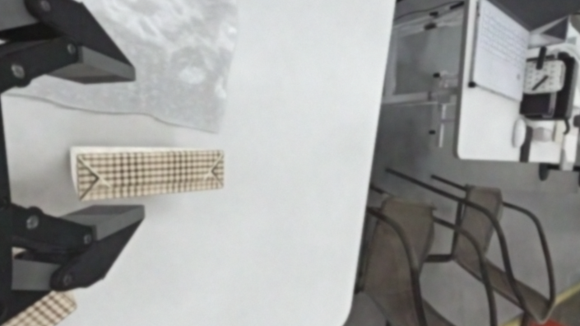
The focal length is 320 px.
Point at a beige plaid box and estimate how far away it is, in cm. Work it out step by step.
Location: (98, 182)
Edges: (71, 174), (223, 174)
Size in the image = 223 − 71 = 152 px
True size ≈ 10.1 cm
Depth = focal length × true size ÷ size in the image = 320 × 10.1 ÷ 152 = 21.3 cm
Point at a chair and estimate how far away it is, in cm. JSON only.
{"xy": [398, 239], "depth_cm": 126.3}
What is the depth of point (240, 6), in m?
0.37
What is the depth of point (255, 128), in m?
0.40
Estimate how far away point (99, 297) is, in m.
0.31
